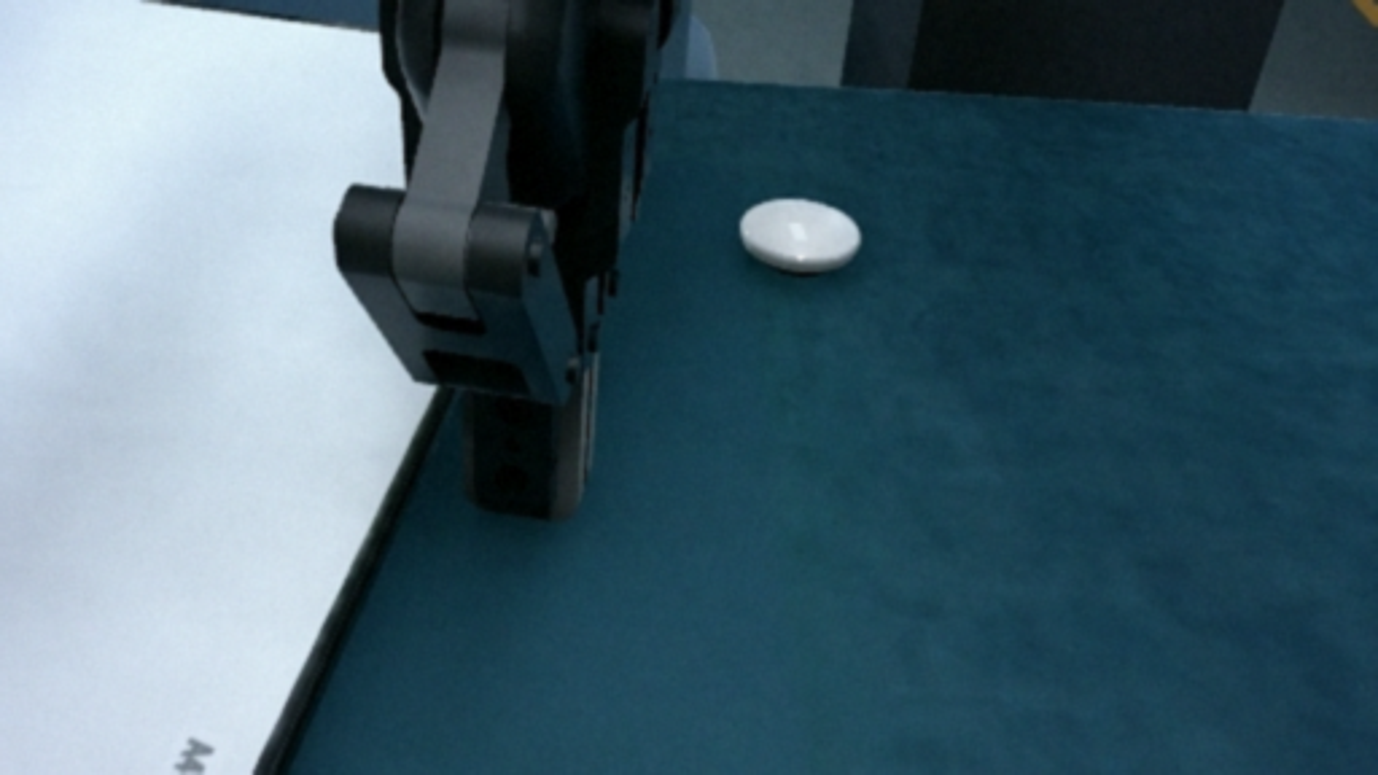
Prompt: How far does the camera sit from the white disc? Report lengths in mm.
Response: 358 millimeters.

Prompt: narrower than 15 millimeters, the white disc?
Response: No.

